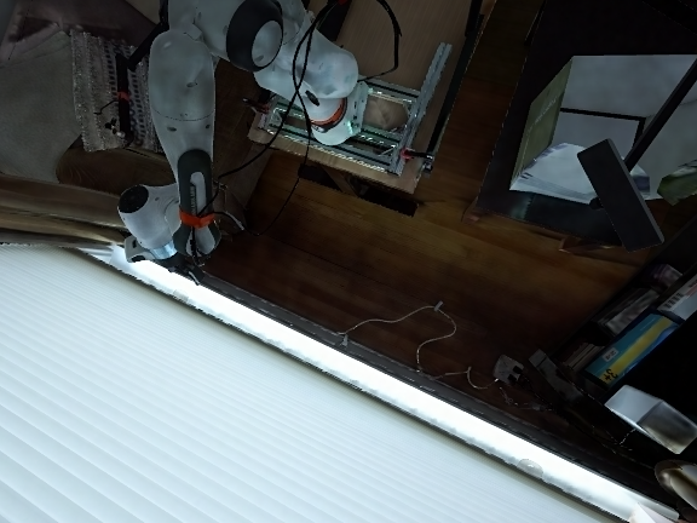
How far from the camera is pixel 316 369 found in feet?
3.33

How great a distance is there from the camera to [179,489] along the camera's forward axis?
40.5cm

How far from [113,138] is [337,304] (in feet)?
4.12

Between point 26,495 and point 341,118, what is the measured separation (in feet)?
3.45

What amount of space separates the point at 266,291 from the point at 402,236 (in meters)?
0.77

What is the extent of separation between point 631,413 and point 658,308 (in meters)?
0.50

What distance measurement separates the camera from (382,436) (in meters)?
0.73

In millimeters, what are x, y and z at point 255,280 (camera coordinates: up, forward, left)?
(-104, 2082, 516)

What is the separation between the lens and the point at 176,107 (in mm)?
597

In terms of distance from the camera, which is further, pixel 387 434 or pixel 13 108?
pixel 13 108

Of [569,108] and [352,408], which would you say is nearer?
[352,408]

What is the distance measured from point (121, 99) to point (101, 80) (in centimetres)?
62.6

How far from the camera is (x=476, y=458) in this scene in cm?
88.9

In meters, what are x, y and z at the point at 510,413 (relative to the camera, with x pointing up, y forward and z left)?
(-0.691, 1.856, -0.720)

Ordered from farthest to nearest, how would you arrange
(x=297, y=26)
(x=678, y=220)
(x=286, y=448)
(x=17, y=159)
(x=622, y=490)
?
(x=678, y=220), (x=17, y=159), (x=622, y=490), (x=297, y=26), (x=286, y=448)

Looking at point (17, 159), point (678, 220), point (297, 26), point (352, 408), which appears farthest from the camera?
point (678, 220)

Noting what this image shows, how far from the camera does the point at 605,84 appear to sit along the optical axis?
3.912ft

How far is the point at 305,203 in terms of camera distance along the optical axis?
204.7cm

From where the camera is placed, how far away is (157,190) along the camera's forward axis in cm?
77.4

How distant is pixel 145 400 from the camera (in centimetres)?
52.0

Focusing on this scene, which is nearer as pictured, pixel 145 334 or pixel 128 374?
pixel 128 374

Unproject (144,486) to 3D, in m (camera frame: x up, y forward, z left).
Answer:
(-0.238, 0.388, 0.217)

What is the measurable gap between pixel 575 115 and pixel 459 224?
2.102ft
